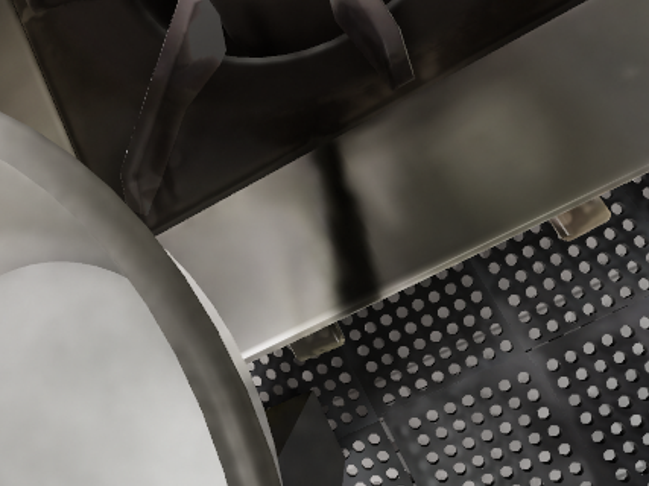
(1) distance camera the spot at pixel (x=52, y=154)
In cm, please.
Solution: 5.7 cm
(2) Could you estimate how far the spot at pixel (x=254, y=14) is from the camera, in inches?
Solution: 10.7 in
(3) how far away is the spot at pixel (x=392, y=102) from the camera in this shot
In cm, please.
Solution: 20.8 cm
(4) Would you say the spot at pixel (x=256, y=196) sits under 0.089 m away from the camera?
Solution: no
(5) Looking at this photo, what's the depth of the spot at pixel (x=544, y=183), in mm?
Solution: 200 mm
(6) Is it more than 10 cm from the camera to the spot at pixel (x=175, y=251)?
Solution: yes
